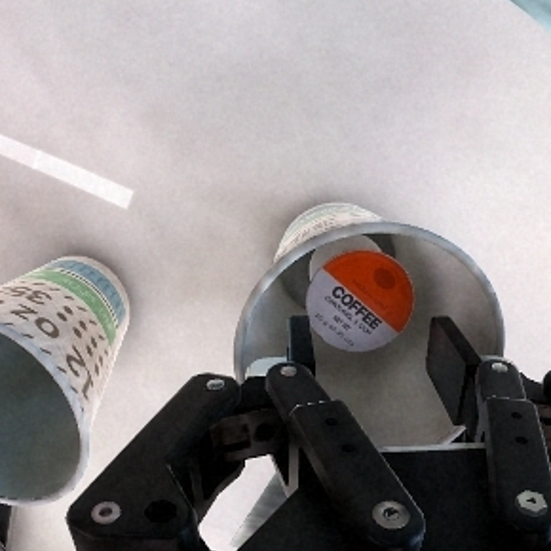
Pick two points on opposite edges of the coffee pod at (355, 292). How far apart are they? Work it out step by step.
True size: about 4.5 cm
Opposite edges: (306, 292), (413, 292)
Size in pixels = 413 - 306 = 107 px
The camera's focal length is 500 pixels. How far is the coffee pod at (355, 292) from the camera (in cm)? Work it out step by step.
Distance from the camera = focal length * true size / size in pixels = 500 * 4.5 / 107 = 21.0 cm
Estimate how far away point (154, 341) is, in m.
0.275
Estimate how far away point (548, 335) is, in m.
0.273
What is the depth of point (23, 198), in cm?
23.6
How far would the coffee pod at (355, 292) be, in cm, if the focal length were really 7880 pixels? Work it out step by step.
Distance from the camera = focal length * true size / size in pixels = 7880 * 4.5 / 107 = 331.4 cm
